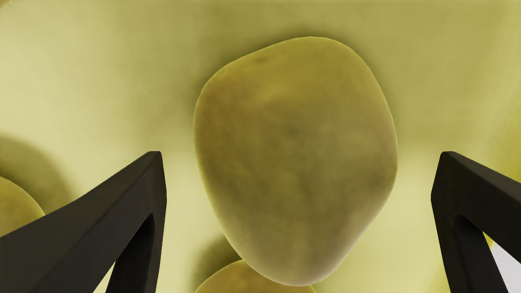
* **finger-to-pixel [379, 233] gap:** 6.4 centimeters
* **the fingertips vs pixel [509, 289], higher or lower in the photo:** Higher
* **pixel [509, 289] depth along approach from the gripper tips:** 3.3 centimeters
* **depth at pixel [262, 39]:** 13.1 centimeters
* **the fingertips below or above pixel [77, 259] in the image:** Above
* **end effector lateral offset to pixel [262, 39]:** 0.9 centimeters left
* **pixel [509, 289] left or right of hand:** Right
